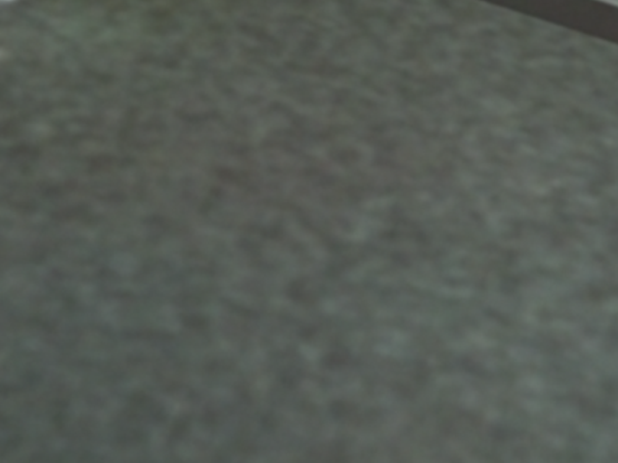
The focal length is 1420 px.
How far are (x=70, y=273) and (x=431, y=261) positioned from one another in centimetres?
24.0

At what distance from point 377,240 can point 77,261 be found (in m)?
0.20

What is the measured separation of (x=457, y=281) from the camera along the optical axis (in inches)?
37.44

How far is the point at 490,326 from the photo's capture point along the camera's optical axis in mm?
925

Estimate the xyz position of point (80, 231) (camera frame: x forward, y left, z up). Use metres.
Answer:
(0.945, 0.150, 0.000)

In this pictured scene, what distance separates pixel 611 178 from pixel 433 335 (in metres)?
0.23

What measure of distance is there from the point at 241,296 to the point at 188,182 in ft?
0.37

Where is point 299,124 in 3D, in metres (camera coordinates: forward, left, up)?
(1.050, 0.007, 0.079)

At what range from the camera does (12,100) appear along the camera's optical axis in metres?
1.03

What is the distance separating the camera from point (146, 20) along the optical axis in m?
1.12

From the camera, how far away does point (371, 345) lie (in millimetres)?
901

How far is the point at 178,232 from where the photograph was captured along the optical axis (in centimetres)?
95.4

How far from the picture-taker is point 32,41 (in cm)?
108.3

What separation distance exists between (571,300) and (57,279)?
340mm

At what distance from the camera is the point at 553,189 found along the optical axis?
1.03m

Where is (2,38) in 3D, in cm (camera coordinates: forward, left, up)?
(108.1, 22.9, 14.4)

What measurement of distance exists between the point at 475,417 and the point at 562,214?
209 mm

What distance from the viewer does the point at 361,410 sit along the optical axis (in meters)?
0.86
